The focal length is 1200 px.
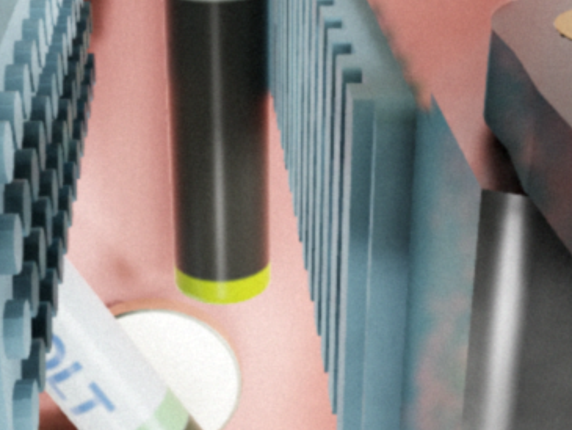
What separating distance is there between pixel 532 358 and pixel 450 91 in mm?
13

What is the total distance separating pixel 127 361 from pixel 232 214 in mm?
20

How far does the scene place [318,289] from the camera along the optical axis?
7.7 centimetres

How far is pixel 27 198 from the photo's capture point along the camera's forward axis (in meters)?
0.066

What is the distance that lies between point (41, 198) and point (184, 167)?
0.043m

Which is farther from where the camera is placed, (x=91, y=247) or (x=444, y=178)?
(x=91, y=247)

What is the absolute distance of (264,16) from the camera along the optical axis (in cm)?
11.2

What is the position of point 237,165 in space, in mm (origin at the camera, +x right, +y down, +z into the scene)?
(-5, -5, 117)

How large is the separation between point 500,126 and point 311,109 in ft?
0.105

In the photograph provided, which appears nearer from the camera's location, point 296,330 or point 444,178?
point 444,178

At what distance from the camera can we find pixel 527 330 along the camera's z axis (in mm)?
47

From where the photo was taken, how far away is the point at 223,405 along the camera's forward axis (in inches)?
5.38

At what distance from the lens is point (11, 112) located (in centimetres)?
6.2

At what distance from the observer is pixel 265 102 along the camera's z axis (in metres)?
0.116

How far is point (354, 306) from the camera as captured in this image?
0.063 metres

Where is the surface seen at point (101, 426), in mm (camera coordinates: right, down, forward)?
(-19, 22, 125)
